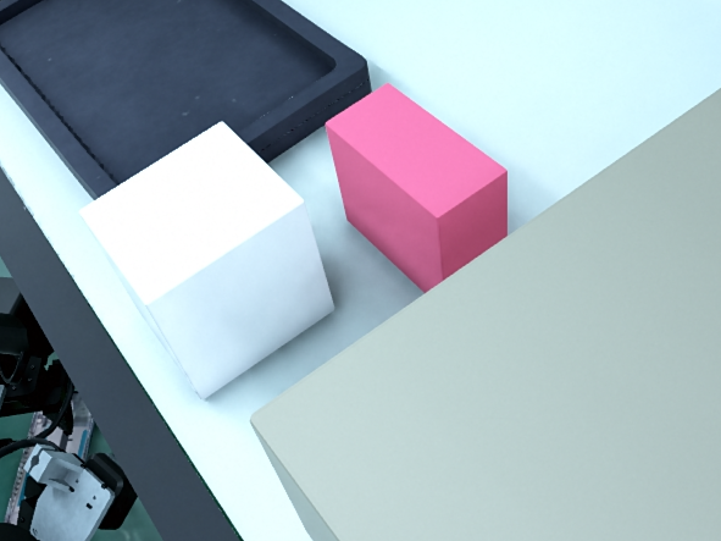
Q: To pick up the white box at (232, 291), how wide is it across? A rough figure will do.
A: 8cm
Q: camera to the white box at (232, 291) distance pls
A rough figure will do.
A: 34cm
Q: For the log: distance between the pink box at (410, 158) and the white box at (232, 291)? A rough figure will do.
A: 9cm
Q: Tell me how far into the scene the pink box at (410, 158) sits, measured from the camera. A rough figure will do.
A: 34cm
